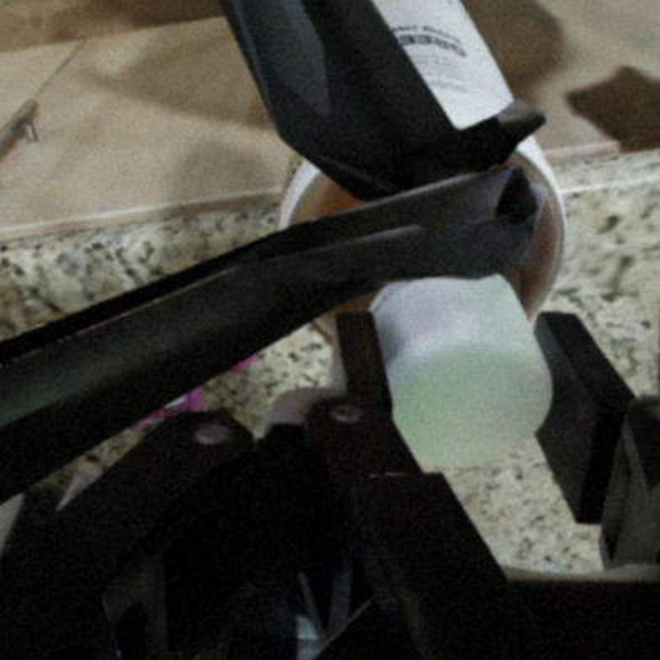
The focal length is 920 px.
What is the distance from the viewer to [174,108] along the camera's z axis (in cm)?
90.7

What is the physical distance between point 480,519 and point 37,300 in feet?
1.205

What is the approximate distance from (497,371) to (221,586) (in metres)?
0.059

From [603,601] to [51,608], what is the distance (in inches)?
2.19

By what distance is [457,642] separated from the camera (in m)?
0.081

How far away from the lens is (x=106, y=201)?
0.718 meters

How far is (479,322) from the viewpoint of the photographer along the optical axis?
152 mm

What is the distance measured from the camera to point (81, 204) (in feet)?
2.363

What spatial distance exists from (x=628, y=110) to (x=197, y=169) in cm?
34.5

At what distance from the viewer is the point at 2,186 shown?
0.786 meters

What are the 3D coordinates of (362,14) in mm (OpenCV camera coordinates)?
(3, -32, 91)

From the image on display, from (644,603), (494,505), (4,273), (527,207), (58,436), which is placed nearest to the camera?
(58,436)

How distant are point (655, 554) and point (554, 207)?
0.344 feet

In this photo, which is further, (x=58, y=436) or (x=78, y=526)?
(x=78, y=526)

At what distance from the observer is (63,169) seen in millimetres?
800

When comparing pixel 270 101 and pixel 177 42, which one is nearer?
pixel 270 101

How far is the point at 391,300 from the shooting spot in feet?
0.545

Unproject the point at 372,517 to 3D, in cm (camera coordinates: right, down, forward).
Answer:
(0.4, 2.0, 9.7)

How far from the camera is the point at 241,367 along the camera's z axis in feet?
2.070

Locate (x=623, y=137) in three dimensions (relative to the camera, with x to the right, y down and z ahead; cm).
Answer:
(21.4, -14.1, 67.5)

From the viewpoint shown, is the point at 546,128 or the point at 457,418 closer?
the point at 457,418

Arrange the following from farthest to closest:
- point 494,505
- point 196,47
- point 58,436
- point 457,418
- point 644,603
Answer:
1. point 196,47
2. point 494,505
3. point 457,418
4. point 644,603
5. point 58,436
